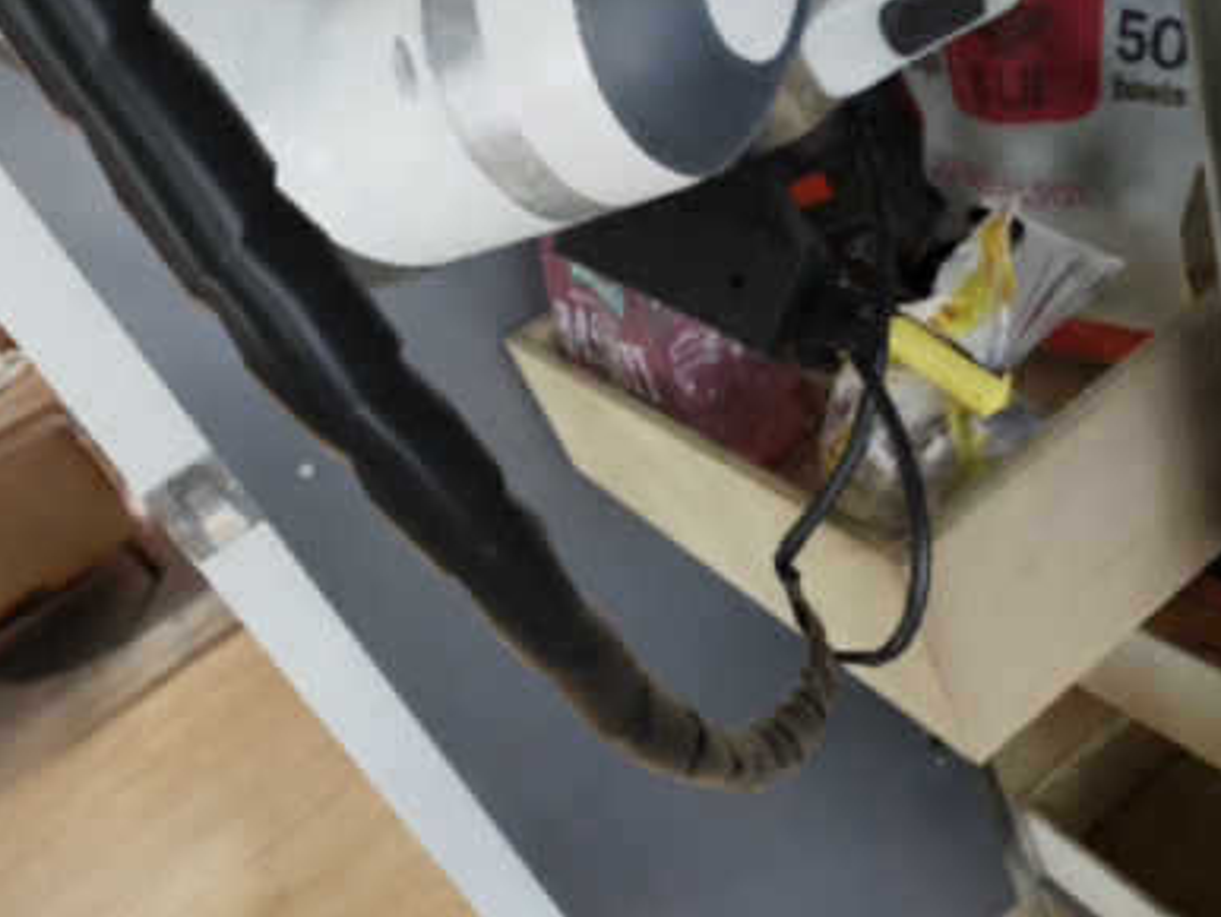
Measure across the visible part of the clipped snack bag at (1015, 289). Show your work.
Real size ≈ 4.7 cm
Edges: (965, 242), (1054, 325)
Size in the image = √((1054 - 965)² + (325 - 242)²) = 122 px
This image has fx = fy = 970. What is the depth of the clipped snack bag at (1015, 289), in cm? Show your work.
Depth = focal length × real size / size in the image = 970 × 4.7 / 122 = 37.4 cm
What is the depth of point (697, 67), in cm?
23.2
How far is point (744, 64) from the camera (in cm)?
23.9
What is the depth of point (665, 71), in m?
0.230
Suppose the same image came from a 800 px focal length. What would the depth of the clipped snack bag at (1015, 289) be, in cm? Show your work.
Depth = focal length × real size / size in the image = 800 × 4.7 / 122 = 30.8 cm
